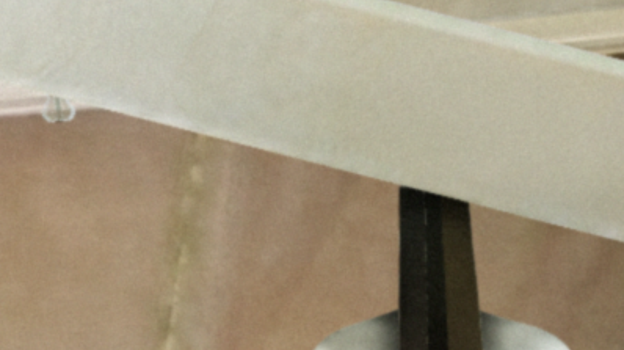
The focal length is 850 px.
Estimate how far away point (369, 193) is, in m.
1.080
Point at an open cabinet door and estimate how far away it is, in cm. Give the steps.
Location: (199, 7)
Opposite edges: (374, 178), (418, 7)
Size in pixels = √((418 − 374)² + (178 − 7)²) = 177 px
Real size ≈ 2.5 cm
Depth = focal length × real size / size in pixels = 850 × 2.5 / 177 = 12.0 cm
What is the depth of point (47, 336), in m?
1.107
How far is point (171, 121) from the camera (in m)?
0.120
